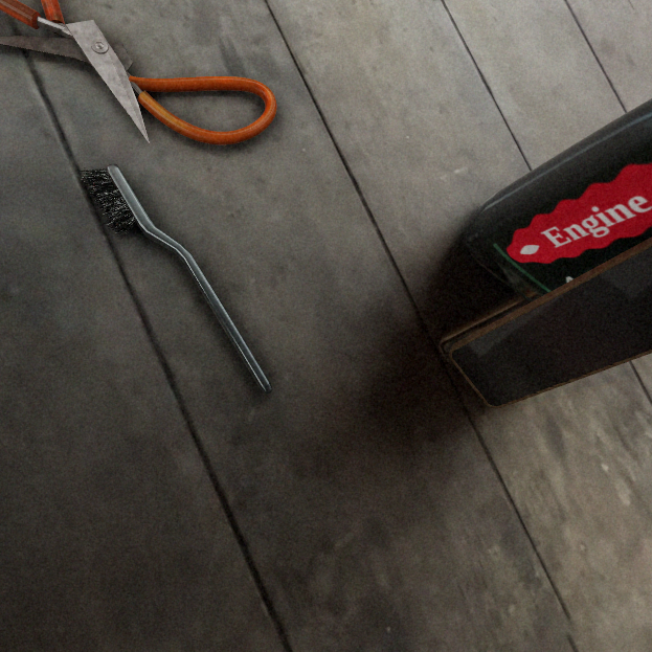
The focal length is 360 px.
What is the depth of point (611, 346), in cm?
22.7
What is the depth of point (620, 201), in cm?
20.3
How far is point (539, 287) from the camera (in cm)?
28.7
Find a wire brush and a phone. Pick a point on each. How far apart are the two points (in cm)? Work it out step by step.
Wire brush: at (133, 205), depth ≈ 22.9 cm
Phone: at (629, 313), depth ≈ 21.6 cm
Difference across the image ≈ 31.1 cm
Depth difference = 22.9 − 21.6 = 1.3 cm
Straight-line distance = √(difference across the image² + depth difference²) = √(31.1² + 1.3²) = 31.1 cm
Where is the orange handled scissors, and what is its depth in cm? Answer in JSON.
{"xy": [110, 65], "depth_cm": 24.5}
